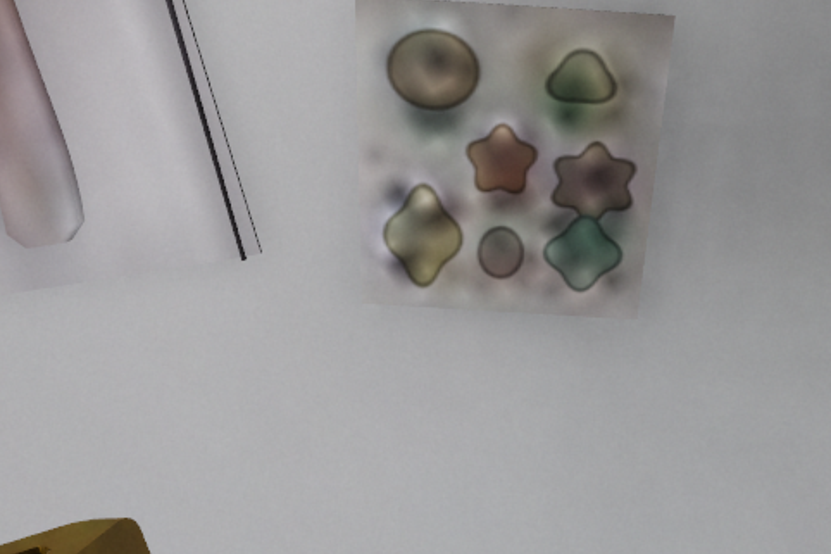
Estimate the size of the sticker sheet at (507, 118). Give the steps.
Real size ≈ 7.5 cm
Edges: (495, 310), (515, 5)
Size in pixels = sqrt((515 - 495)^2 + (310 - 5)^2) = 306 px
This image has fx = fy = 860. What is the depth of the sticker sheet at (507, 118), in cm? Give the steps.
Distance = focal length * real size / size in pixels = 860 * 7.5 / 306 = 21.1 cm
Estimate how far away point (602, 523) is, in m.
0.255
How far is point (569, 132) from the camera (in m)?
0.204
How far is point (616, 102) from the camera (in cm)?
20.1
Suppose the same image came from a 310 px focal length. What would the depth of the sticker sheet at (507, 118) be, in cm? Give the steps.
Distance = focal length * real size / size in pixels = 310 * 7.5 / 306 = 7.6 cm
